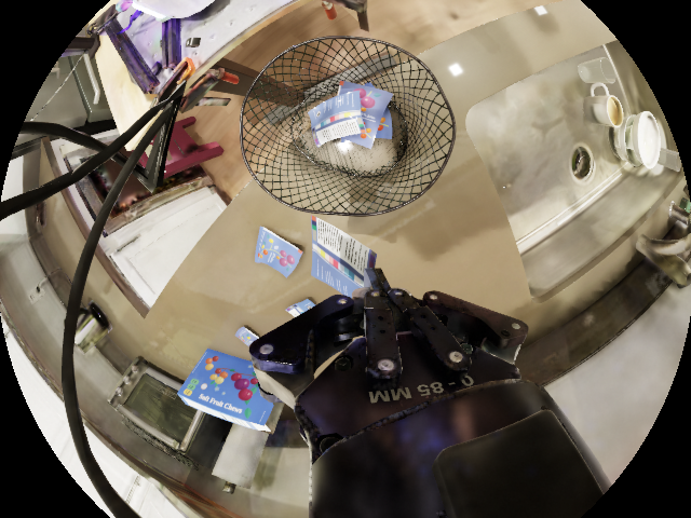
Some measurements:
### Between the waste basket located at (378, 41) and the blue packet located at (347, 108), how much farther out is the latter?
Approximately 94 mm

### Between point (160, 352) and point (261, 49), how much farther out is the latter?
Approximately 209 mm

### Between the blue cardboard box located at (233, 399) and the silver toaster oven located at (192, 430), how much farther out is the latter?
Approximately 136 mm

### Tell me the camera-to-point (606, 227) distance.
Approximately 329 mm

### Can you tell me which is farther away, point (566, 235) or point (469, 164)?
Point (566, 235)

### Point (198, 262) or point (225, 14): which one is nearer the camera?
Point (225, 14)

